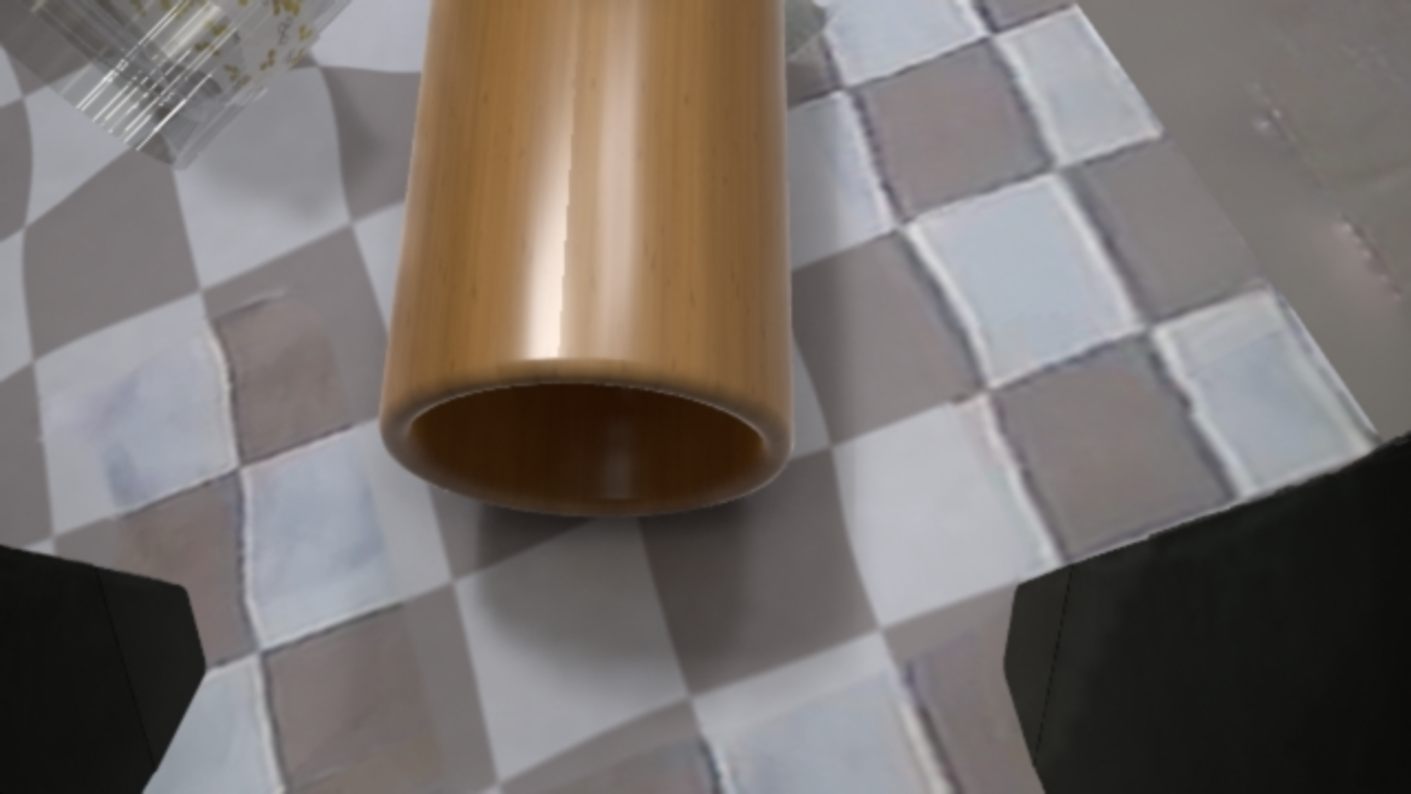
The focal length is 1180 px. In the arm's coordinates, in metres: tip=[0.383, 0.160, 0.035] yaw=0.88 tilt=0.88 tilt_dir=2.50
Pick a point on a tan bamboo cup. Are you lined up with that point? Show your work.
Tan bamboo cup: at (594, 325)
Where the gripper would land if lowered vertically: (680, 718)
Error right in the picture ≈ -0.008 m
Error up in the picture ≈ 0.047 m
Picture right, in the arm's axes = (cos(yaw), sin(yaw)) = (cos(0.88), sin(0.88)) = (0.637, 0.771)
Picture up, in the arm's axes = (-sin(yaw), cos(yaw)) = (-0.771, 0.637)
Move = error right * picture right + error up * picture up = -0.008 * (0.637, 0.771) + 0.047 * (-0.771, 0.637) = (-0.041, 0.024) m
Target = tip + move = (0.383, 0.160) + (-0.041, 0.024) = (0.342, 0.184) m
Distance to move = sqrt((-0.041)^2 + 0.024^2) = 0.048 m
Lined up (within 0.02 m)? 0.048 >= 0.02, so no
